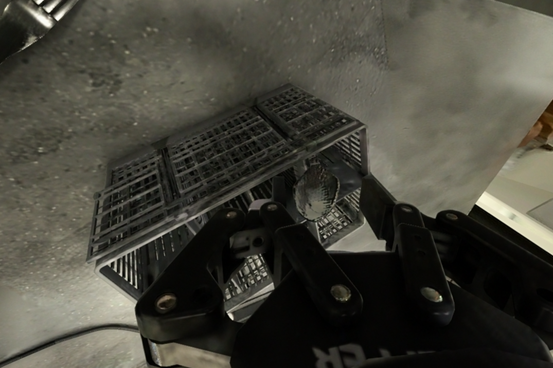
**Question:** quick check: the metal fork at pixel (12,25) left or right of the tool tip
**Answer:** Left.

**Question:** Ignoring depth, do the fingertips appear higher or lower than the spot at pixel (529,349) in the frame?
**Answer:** Higher.

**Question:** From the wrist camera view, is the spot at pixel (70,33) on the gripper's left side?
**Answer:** Yes.

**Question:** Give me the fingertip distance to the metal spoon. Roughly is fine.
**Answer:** Approx. 2 cm.

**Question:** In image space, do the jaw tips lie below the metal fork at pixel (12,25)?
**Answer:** Yes.

